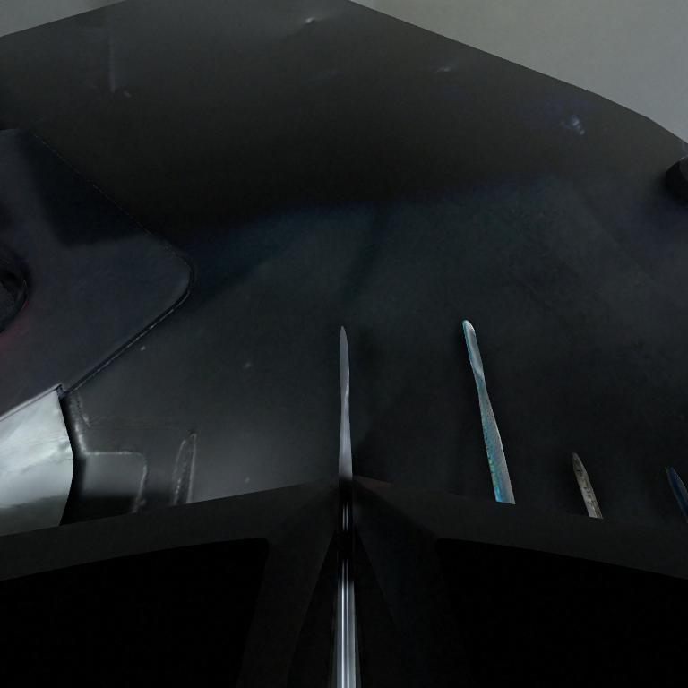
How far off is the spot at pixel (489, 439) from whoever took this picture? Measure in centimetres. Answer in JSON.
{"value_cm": 7.3}

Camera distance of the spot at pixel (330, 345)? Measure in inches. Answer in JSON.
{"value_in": 3.9}

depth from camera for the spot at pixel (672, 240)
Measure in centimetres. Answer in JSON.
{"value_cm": 12.3}

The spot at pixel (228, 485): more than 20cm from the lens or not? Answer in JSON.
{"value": false}

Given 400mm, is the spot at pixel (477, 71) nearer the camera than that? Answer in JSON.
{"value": true}

